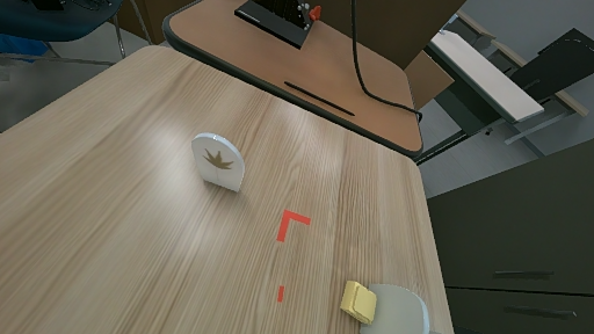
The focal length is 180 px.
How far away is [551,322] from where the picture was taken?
0.53 m

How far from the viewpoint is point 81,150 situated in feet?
0.69

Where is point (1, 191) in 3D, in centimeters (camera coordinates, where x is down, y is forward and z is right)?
(2.4, 17.0, -27.9)

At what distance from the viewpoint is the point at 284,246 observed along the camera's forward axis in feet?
0.77

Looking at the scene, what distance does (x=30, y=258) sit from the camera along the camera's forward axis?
15.7 cm

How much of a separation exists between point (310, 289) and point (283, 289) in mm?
34

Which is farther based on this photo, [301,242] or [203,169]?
[301,242]

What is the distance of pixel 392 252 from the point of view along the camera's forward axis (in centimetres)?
28.7

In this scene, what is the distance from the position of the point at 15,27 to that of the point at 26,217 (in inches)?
33.58

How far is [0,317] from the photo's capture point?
13.8 cm

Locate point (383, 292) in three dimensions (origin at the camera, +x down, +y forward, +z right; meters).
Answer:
(0.152, 0.218, 0.105)

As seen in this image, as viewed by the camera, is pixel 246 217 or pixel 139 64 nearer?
pixel 246 217

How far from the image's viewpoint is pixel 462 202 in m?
0.88

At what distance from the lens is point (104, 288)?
16.4 cm

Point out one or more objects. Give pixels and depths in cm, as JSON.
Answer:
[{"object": "white card", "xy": [211, 158], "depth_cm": 19.6}]

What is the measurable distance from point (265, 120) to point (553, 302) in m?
0.98

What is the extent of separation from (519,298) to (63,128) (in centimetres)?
119.5
